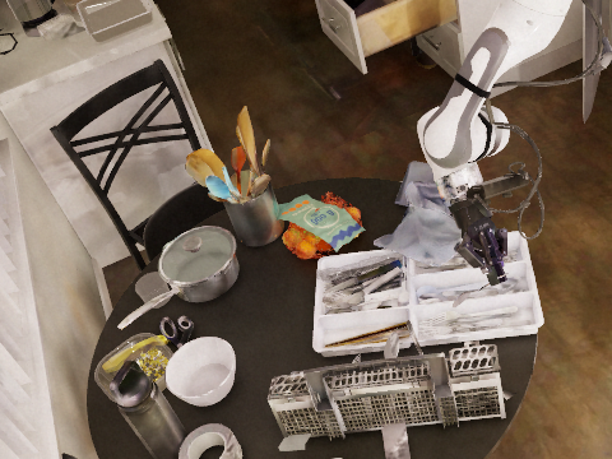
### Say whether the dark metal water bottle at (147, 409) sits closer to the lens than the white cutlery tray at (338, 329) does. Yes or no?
yes

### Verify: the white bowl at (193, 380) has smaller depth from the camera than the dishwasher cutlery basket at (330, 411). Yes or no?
no

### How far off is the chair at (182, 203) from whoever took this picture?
2.72 meters

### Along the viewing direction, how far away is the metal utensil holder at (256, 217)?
2.01 meters

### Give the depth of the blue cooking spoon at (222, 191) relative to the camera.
1.93 meters

